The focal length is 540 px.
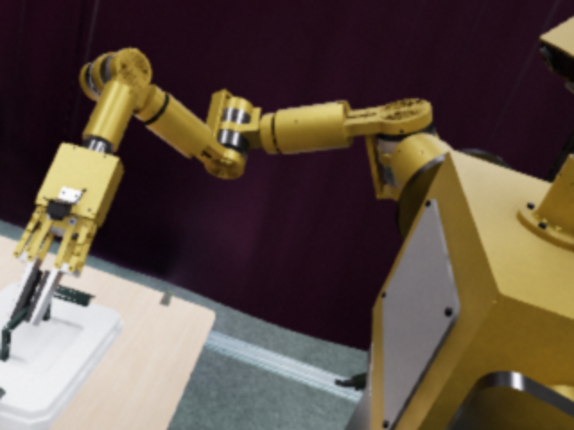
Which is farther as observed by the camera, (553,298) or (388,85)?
(388,85)

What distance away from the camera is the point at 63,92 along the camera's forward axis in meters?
2.048

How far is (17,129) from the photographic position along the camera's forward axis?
2123 millimetres

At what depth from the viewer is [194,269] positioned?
2.223 metres

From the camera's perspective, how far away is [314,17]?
71.71 inches

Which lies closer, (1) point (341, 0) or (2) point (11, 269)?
(2) point (11, 269)

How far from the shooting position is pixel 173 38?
1.884m

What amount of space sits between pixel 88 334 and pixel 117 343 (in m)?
0.326

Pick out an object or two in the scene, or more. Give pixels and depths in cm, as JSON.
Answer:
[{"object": "white box lid", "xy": [20, 368], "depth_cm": 63.2}]

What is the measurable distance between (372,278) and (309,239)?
300 millimetres

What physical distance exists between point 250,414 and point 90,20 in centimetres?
151.1

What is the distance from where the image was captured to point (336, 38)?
5.874ft

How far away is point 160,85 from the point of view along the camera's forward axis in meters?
1.954

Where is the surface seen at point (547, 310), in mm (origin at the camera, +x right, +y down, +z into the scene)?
(178, 65, 374)

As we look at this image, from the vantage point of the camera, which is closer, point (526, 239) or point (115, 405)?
point (526, 239)

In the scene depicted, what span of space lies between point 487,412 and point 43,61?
2098mm

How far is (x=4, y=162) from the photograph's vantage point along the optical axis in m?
2.196

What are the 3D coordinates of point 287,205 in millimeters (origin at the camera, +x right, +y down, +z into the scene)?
(2, -38, 2041)
